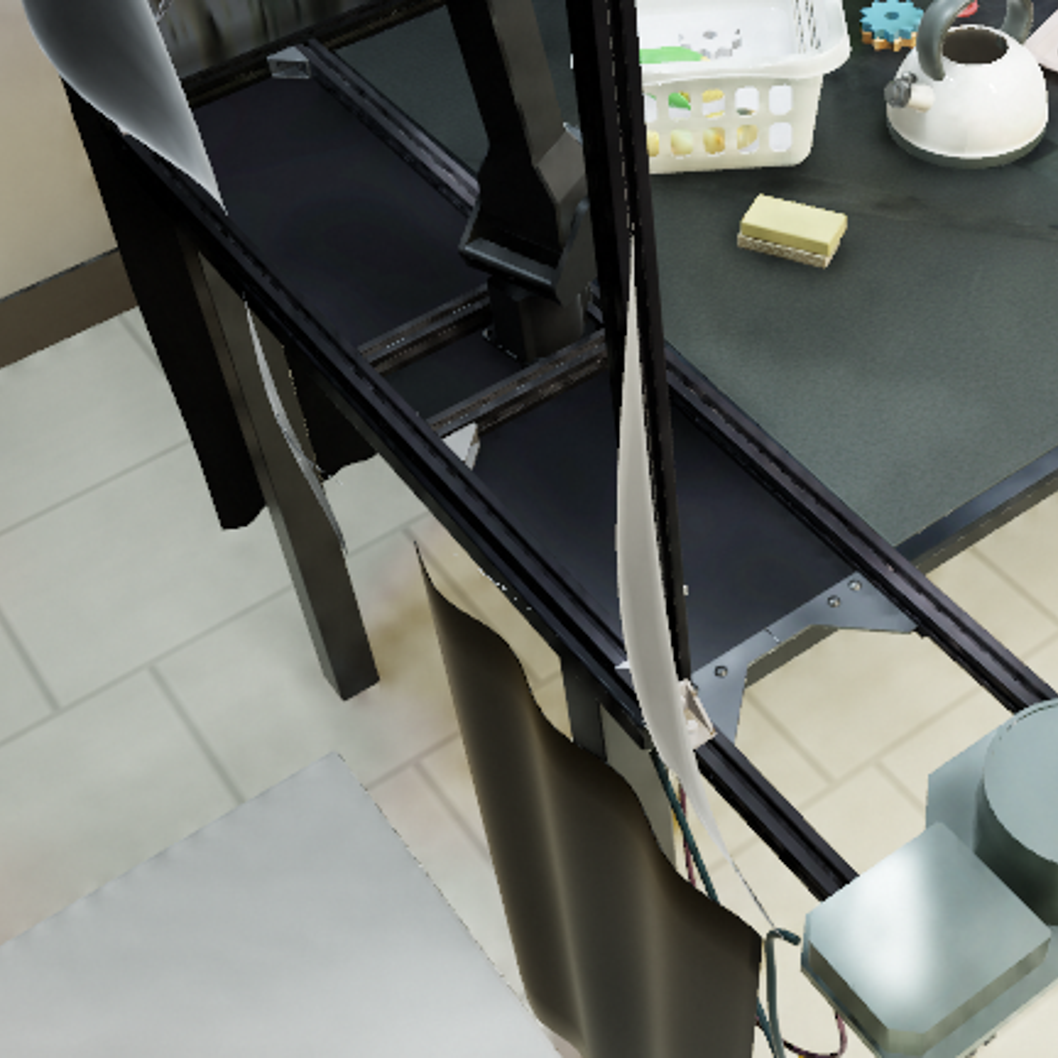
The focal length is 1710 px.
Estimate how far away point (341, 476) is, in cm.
220.1
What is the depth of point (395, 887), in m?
0.97
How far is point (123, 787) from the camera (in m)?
1.90
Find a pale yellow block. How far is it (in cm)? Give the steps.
Position in the image: (814, 233)
Endpoints: (746, 213), (842, 237)
Apparent span = √((842 - 746)² + (237 - 213)²) = 99 px
True span ≈ 7.4 cm
Distance = focal length · true span / apparent span = 1710 · 7.4 / 99 = 127.8 cm
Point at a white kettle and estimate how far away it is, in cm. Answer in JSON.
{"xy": [944, 113], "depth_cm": 129.9}
